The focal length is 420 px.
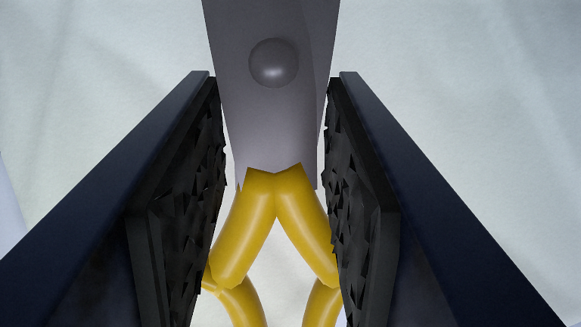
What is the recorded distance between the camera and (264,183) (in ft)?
0.28

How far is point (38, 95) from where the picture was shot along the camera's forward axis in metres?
0.23

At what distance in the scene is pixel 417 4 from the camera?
0.23m

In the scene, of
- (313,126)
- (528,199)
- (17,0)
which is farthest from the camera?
(528,199)

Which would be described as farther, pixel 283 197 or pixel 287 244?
pixel 287 244

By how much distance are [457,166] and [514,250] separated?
0.209 ft

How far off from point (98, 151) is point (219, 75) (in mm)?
178

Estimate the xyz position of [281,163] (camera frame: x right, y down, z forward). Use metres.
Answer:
(-0.002, 0.000, 0.086)

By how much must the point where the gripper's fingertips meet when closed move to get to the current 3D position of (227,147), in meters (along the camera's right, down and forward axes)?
(-0.032, -0.003, 0.144)

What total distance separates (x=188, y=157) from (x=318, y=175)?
0.607 feet

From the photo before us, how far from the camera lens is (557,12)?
0.22 meters

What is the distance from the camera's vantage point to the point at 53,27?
22.2cm

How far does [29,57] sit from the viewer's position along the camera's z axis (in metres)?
0.22

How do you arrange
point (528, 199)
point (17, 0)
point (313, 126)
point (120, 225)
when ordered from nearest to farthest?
point (120, 225) < point (313, 126) < point (17, 0) < point (528, 199)

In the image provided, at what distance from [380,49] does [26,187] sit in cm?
21.0

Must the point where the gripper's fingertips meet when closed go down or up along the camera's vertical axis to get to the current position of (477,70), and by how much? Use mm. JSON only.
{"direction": "up", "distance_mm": 44}

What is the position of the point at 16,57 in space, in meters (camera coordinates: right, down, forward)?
(-0.146, -0.056, 0.223)

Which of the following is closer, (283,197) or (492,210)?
(283,197)

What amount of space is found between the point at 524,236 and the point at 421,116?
0.313 ft

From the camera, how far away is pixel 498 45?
0.23 meters

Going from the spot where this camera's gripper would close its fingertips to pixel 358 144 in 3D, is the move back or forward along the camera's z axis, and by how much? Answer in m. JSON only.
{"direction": "back", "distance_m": 0.036}

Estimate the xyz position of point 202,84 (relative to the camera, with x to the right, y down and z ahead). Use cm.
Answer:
(-1.6, -1.5, 7.8)

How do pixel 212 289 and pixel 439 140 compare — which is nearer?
pixel 212 289

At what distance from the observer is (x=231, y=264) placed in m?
0.09

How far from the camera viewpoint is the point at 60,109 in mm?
226

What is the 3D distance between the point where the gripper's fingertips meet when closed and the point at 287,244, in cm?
16.3

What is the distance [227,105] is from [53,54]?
189 mm
